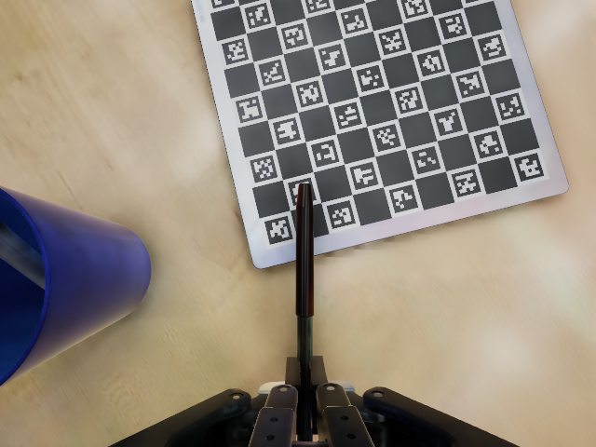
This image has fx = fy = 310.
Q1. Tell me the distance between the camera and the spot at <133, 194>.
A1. 0.206 m

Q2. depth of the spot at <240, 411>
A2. 0.118 m

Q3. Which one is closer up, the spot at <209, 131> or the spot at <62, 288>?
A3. The spot at <62, 288>

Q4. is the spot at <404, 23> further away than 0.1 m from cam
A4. Yes

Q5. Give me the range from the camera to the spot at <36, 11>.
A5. 0.217 m

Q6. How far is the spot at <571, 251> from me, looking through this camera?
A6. 0.198 m

